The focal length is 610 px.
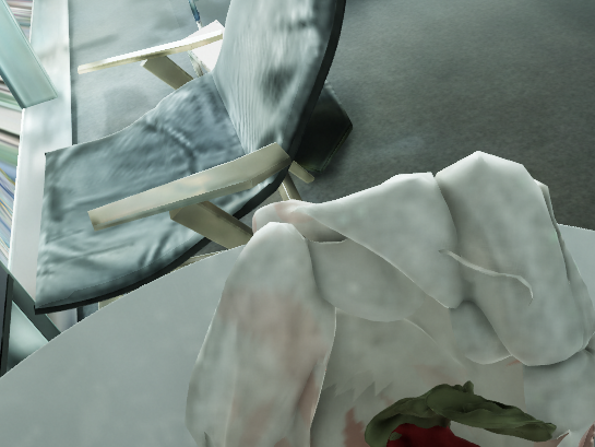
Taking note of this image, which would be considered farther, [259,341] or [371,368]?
[371,368]

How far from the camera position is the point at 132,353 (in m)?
0.628

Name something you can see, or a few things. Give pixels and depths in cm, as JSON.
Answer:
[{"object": "olive cloth", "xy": [521, 424], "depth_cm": 34.3}]

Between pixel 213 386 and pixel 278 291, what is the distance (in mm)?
83

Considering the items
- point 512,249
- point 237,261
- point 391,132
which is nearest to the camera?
point 512,249

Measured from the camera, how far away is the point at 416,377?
1.735 ft

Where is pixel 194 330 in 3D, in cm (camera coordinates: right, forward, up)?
(-10.6, 63.2, -11.1)

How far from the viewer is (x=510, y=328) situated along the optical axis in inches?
15.68

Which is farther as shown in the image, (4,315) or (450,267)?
(4,315)

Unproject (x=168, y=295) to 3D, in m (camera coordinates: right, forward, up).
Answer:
(-0.142, 0.679, -0.080)

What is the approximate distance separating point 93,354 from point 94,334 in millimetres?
27

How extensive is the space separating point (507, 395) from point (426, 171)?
1.446 m

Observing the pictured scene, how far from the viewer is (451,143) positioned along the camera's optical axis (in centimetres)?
196.2

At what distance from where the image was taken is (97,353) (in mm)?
639

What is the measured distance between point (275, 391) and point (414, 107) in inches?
71.24

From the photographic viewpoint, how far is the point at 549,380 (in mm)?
412

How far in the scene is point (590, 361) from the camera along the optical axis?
0.435 metres

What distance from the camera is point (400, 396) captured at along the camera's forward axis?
1.702 feet
